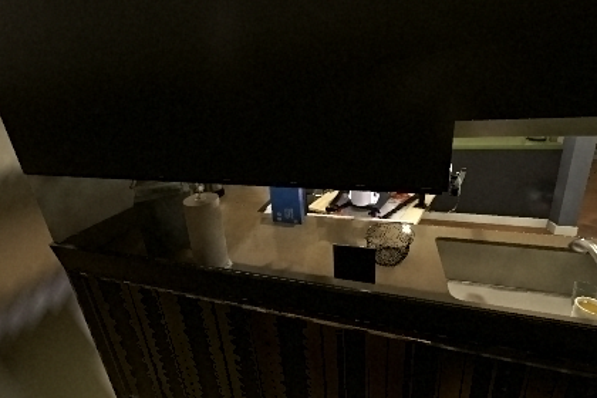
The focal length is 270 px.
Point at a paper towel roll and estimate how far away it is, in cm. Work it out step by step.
Position in the image: (203, 246)
Endpoints: (189, 234), (222, 228)
Span in the image = sqrt((222 - 189)^2 + (234 - 228)^2) = 34 px
Physical span ≈ 12.1 cm
Distance from the camera = focal length * physical span / span in the image = 270 * 12.1 / 34 = 96.1 cm
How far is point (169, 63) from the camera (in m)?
0.715
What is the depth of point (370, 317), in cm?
78.8
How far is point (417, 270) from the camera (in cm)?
99.5
